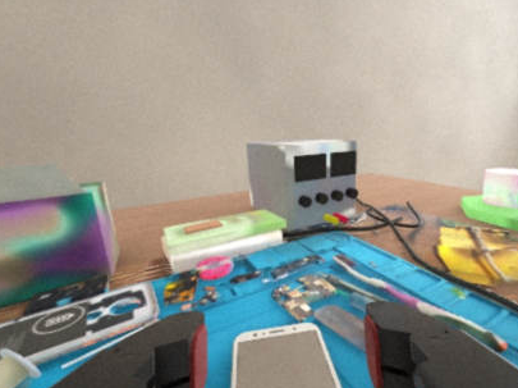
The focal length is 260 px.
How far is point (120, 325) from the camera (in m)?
0.235
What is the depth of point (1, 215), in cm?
27.6
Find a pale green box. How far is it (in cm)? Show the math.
Pixel: (251, 223)
Opposite edges: (166, 242), (275, 215)
Apparent size = sqrt((275 - 166)^2 + (242 - 215)^2) = 112 px
True size ≈ 17.0 cm
Distance from the camera = focal length * true size / apparent size = 260 * 17.0 / 112 = 39.5 cm
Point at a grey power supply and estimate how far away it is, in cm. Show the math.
Pixel: (311, 186)
Opposite edges: (301, 139), (303, 227)
Apparent size = sqrt((303 - 301)^2 + (227 - 139)^2) = 88 px
True size ≈ 16.6 cm
Distance from the camera = focal length * true size / apparent size = 260 * 16.6 / 88 = 49.0 cm
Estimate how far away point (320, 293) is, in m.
0.276
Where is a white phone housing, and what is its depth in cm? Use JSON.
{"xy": [47, 332], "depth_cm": 22.9}
